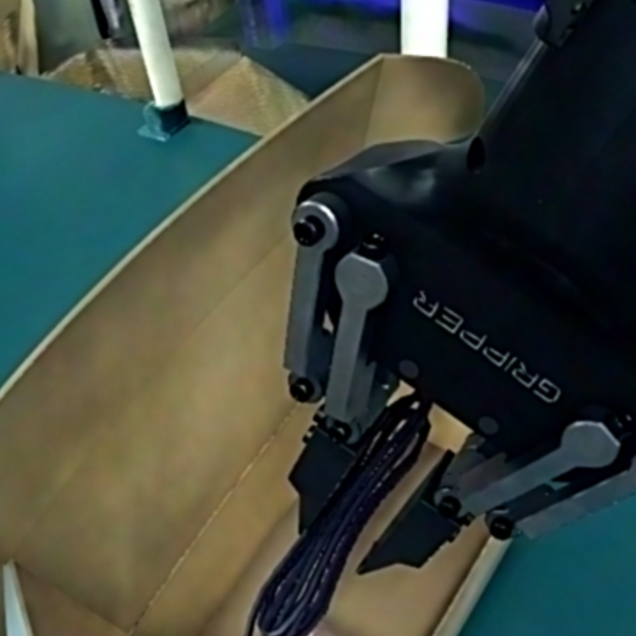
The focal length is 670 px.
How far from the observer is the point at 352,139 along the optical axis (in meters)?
0.202

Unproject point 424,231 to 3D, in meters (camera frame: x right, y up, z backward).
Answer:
(0.018, 0.016, -0.119)

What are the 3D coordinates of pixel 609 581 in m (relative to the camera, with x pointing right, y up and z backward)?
(0.128, -0.115, -0.259)

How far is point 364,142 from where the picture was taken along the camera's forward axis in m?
0.211

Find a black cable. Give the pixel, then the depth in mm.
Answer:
[341,505], 203 mm

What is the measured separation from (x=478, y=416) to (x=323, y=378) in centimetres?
3.8

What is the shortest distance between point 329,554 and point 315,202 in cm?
11.7

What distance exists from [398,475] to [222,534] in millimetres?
89

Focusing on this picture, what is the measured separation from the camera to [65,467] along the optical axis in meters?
0.155

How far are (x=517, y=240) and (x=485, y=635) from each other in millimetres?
217

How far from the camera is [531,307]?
11.5 cm

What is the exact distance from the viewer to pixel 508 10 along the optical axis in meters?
1.799

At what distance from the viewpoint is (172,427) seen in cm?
19.7

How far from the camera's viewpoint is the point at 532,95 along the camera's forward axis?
93mm

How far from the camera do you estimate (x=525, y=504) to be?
0.137m
